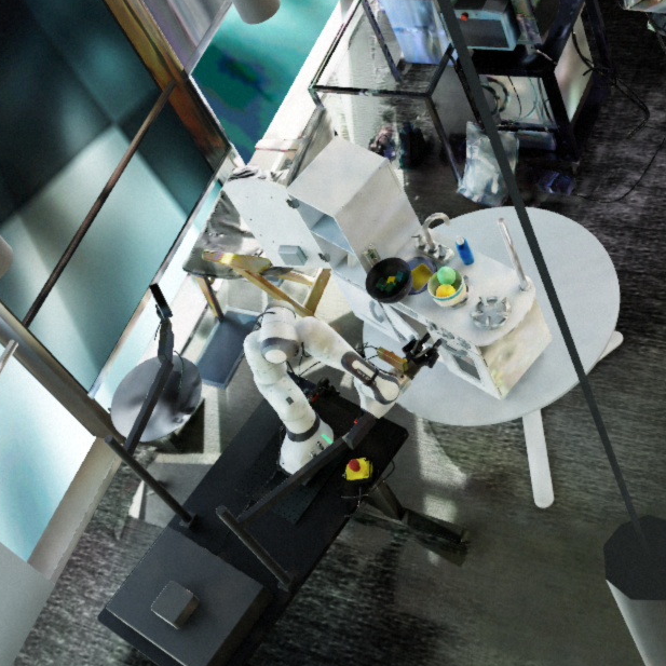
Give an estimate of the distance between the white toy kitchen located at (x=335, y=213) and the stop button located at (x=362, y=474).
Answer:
3 feet.
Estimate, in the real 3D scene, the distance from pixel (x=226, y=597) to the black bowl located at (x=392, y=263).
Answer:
4 feet.
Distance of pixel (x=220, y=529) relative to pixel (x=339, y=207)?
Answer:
4 feet.
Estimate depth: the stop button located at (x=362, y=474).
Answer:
14 feet.
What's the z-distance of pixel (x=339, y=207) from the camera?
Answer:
14 feet.
